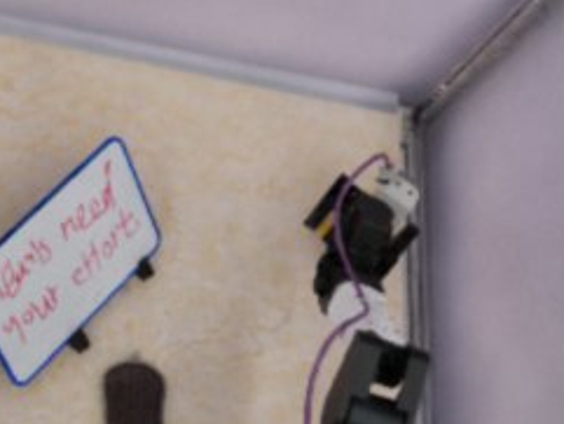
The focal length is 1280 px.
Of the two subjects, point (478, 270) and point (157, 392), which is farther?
point (478, 270)

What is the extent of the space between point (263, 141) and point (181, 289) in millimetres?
290

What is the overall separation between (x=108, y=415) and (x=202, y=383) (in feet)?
0.49

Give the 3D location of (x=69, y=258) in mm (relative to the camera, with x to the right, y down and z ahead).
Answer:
(-283, 62, 1707)

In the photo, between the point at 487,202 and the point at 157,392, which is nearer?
the point at 157,392

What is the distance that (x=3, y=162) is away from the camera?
1.85 meters

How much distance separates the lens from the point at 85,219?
1710 mm

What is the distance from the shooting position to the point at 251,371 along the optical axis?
73.06 inches

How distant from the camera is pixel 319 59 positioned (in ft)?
6.70

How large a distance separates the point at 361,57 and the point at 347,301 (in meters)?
0.55

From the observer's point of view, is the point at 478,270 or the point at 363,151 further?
the point at 363,151

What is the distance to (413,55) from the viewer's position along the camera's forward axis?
6.646 feet

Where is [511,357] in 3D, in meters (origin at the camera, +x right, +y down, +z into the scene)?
(0.318, 0.201, 1.777)

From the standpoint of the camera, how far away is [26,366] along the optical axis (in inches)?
67.04

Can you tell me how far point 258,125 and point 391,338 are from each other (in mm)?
612

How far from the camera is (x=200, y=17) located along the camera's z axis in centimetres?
193.5

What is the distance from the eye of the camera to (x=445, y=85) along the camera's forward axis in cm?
208.4
